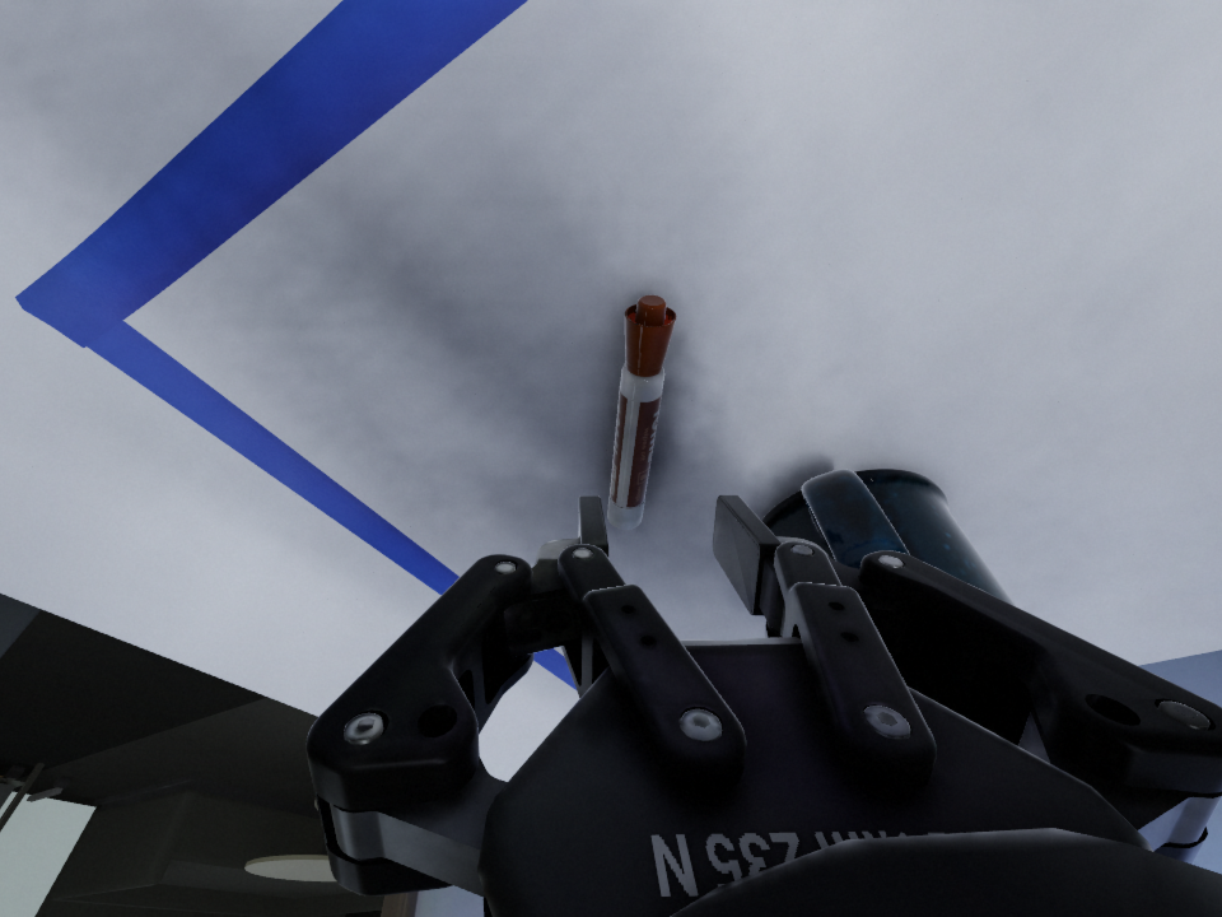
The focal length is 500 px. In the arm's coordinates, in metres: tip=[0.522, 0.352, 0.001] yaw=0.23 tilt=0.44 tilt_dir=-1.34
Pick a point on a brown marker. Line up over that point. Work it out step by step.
Brown marker: pixel (629, 427)
Spot straight below the gripper: (638, 425)
Gap right in the image ≈ -0.004 m
Gap up in the image ≈ -0.002 m
Image right, in the arm's axes = (cos(yaw), sin(yaw)) = (cos(0.23), sin(0.23)) = (0.974, 0.228)
Image up, in the arm's axes = (-sin(yaw), cos(yaw)) = (-0.228, 0.974)
Move = gap right × image right + gap up × image up = -0.004 × (0.974, 0.228) + (-0.002) × (-0.228, 0.974) = (-0.003, -0.003) m
New position = tip + move = (0.522, 0.352) + (-0.003, -0.003) = (0.519, 0.349) m
Length of the move = √((-0.003)² + (-0.003)²) = 0.004 m
Lined up before the move (within 0.02 m)? 0.004 < 0.02, so yes
